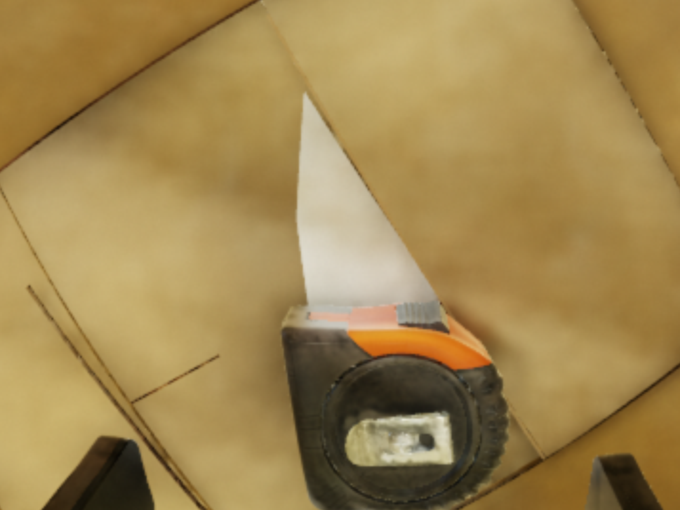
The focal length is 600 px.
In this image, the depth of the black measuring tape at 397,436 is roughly eighteen centimetres.
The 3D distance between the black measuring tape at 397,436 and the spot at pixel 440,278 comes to six centimetres.
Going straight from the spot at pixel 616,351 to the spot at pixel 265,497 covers fifteen centimetres.
